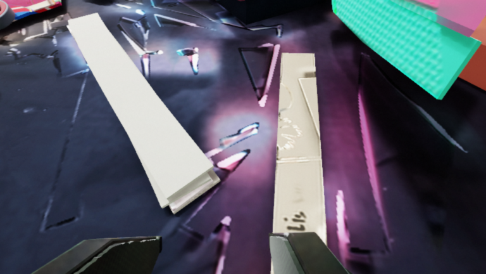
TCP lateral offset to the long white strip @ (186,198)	2.3 cm left
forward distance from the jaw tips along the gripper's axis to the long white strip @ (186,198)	4.1 cm
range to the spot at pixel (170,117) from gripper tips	9.5 cm
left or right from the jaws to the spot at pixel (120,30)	left
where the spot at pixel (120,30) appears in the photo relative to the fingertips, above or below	above
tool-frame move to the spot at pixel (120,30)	13.0 cm left; 16.6 cm up; 15.3 cm forward
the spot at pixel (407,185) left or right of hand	right
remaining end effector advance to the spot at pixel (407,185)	5.1 cm
